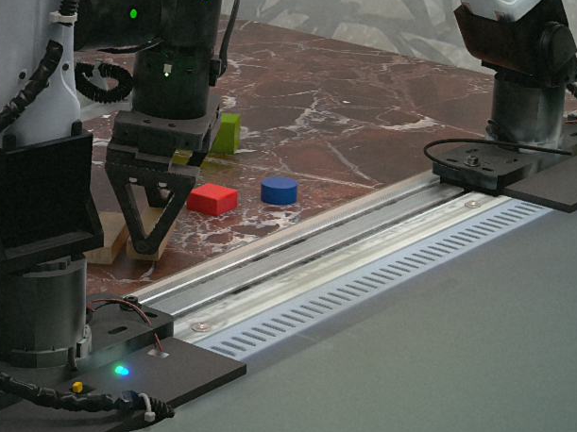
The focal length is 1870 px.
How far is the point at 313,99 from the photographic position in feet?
6.020

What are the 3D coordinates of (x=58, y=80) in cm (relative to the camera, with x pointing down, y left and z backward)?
(-8.2, 13.9, -112.5)

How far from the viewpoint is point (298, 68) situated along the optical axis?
1.945 meters

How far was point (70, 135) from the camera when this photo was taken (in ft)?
3.765

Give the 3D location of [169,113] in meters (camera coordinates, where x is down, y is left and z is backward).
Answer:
(-0.074, 0.086, -1.351)

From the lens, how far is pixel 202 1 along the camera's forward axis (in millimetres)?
1326

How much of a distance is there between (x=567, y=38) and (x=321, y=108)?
312 mm

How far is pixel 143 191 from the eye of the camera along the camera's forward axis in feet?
5.081

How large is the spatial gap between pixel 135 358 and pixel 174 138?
19.8 cm

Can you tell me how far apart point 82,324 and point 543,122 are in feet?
1.905

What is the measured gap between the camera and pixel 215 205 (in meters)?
1.493

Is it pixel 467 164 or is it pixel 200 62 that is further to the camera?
pixel 467 164

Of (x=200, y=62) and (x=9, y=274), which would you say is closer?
(x=9, y=274)

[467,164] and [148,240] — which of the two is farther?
[467,164]

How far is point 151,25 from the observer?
4.270 feet

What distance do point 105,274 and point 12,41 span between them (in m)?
0.306

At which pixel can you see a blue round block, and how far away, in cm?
(274, 195), 152.7 cm

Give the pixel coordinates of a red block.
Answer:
[206,203]

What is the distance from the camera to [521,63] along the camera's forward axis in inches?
61.79
